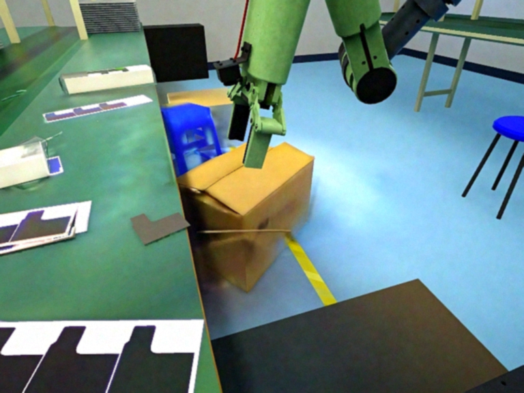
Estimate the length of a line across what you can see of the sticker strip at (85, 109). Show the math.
Actual span: about 27.2 cm
Opposite edges: (45, 118), (147, 97)
Span in pixels = sqrt((147 - 45)^2 + (118 - 97)^2) = 104 px
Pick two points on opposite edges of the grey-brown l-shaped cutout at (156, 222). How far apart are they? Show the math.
Actual span: about 6.5 cm
Opposite edges: (135, 232), (180, 213)
Span in pixels = sqrt((180 - 135)^2 + (232 - 213)^2) = 49 px
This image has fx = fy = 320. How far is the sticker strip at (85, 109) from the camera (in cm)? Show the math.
Distance from the camera = focal length * actual span / span in pixels = 320 * 27.2 / 104 = 83.7 cm
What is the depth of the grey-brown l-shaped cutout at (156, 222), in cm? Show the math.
Distance from the camera = focal length * actual span / span in pixels = 320 * 6.5 / 49 = 42.4 cm
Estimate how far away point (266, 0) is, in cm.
32.0
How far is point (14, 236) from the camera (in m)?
0.42
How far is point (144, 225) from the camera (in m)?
0.45
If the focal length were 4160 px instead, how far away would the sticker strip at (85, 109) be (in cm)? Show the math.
Distance from the camera = focal length * actual span / span in pixels = 4160 * 27.2 / 104 = 1088.0 cm
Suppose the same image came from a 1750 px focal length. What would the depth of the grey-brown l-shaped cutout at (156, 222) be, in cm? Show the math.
Distance from the camera = focal length * actual span / span in pixels = 1750 * 6.5 / 49 = 232.1 cm
